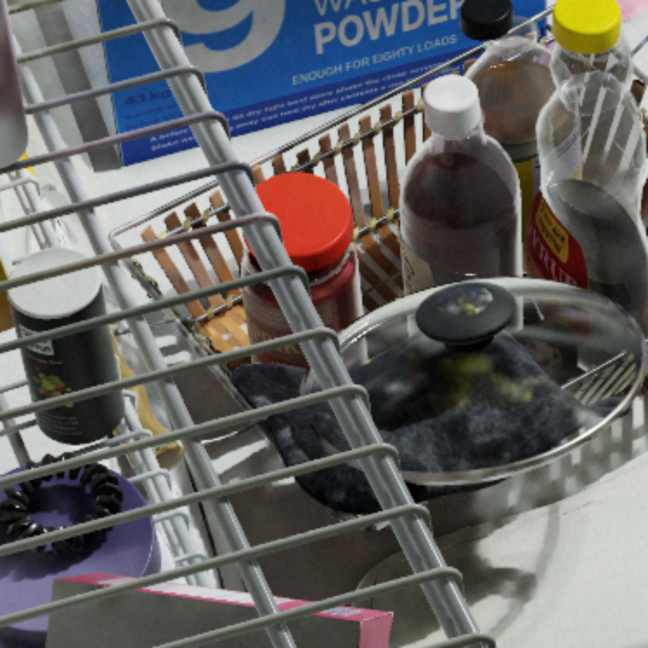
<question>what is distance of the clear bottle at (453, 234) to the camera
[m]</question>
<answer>1.79 meters</answer>
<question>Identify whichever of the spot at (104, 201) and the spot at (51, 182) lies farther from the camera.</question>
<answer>the spot at (51, 182)</answer>
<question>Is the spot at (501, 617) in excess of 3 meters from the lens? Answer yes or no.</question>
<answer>no</answer>
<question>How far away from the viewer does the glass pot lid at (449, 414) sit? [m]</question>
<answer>1.68 meters</answer>
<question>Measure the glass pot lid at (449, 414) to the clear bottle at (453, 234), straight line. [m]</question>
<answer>0.14 meters</answer>
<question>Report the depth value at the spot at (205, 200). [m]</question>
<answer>1.98 meters</answer>
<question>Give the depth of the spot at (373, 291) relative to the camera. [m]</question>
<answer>1.92 meters</answer>
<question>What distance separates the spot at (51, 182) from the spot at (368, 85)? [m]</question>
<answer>0.23 meters</answer>
